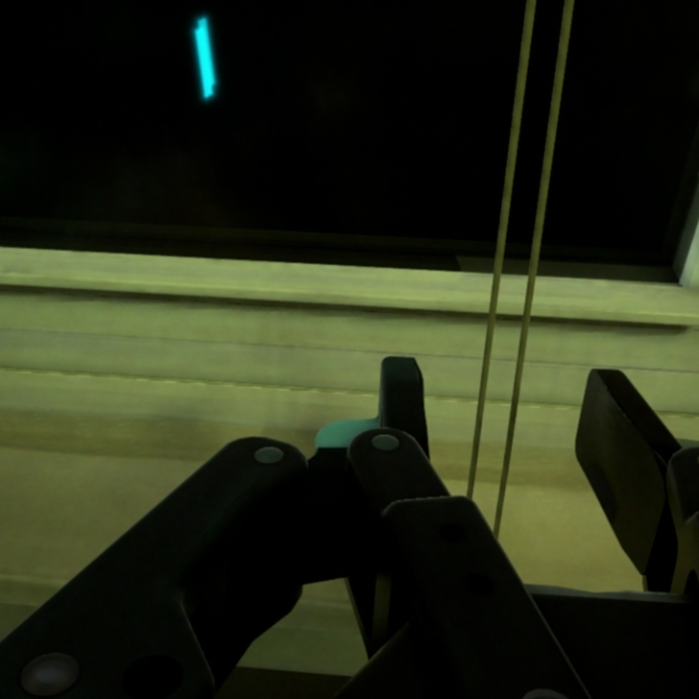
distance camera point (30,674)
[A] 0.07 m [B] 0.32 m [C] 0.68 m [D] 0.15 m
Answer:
[A]
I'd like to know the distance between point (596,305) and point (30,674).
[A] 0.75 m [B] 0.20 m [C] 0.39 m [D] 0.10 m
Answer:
[B]
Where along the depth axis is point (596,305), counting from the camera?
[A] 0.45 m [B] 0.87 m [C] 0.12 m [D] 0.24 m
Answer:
[D]
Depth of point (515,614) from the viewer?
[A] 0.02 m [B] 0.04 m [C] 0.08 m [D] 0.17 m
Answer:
[C]
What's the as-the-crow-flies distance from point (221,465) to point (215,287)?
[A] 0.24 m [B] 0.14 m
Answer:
[B]
